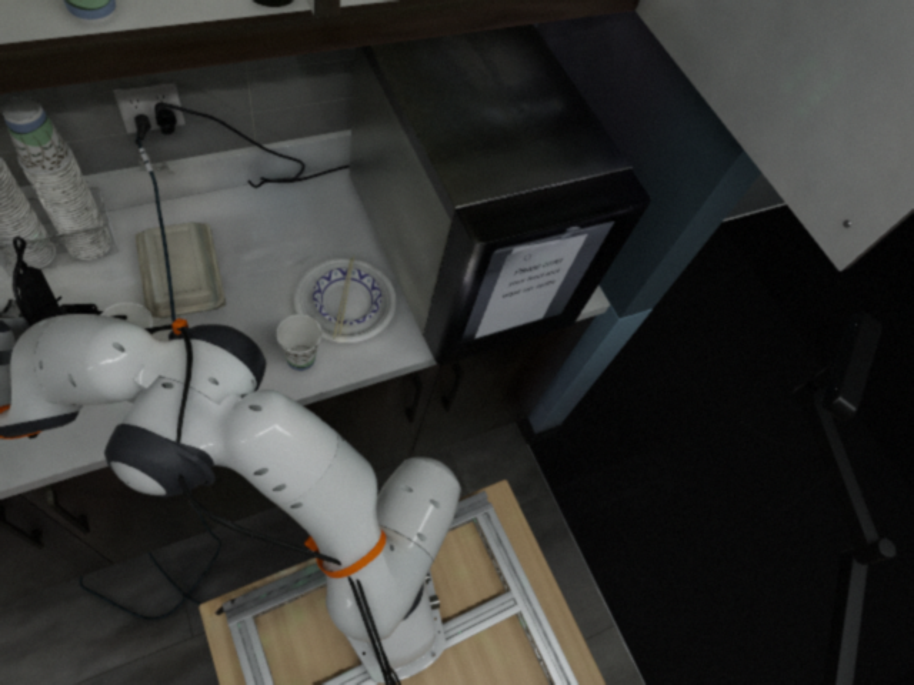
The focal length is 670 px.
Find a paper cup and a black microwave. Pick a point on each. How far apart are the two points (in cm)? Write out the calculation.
Paper cup: pixel (33, 154), depth ≈ 120.2 cm
Black microwave: pixel (533, 190), depth ≈ 118.1 cm
Offset across the image ≈ 89.7 cm
Depth offset = 120.2 − 118.1 = 2.1 cm
Distance = √(offset across the image² + depth offset²) = √(89.7² + 2.1²) = 89.7 cm
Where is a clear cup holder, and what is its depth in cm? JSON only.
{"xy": [64, 253], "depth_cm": 142.1}
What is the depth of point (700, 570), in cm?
225.5
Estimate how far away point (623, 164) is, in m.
1.25
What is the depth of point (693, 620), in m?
2.17
